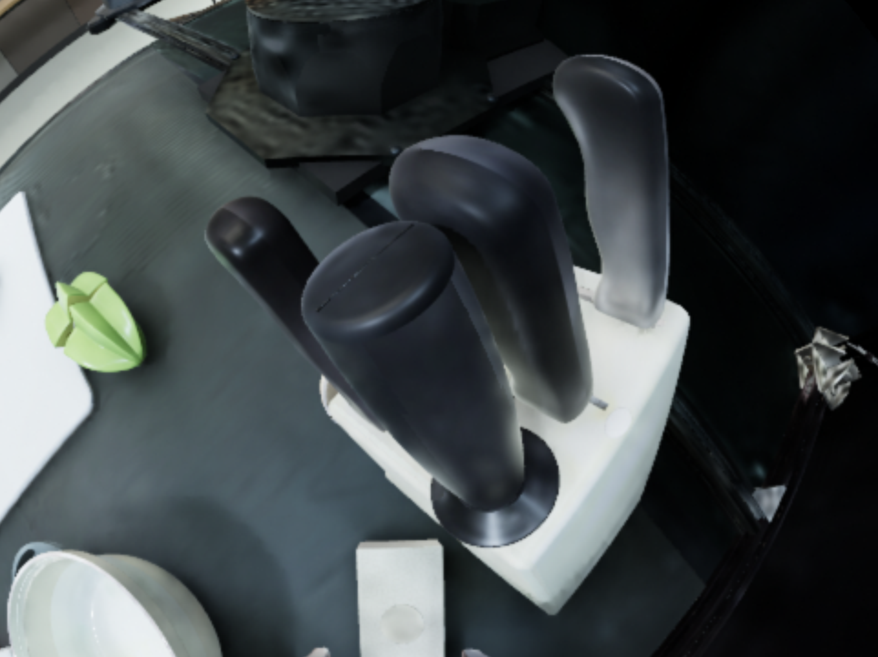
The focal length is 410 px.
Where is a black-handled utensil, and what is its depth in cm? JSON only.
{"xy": [376, 338], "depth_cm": 3.1}
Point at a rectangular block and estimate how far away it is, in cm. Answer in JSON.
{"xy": [389, 612], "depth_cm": 16.2}
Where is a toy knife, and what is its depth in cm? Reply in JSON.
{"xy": [619, 93], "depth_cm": 4.3}
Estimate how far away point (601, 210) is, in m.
0.06
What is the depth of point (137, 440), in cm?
20.3
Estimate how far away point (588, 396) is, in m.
0.07
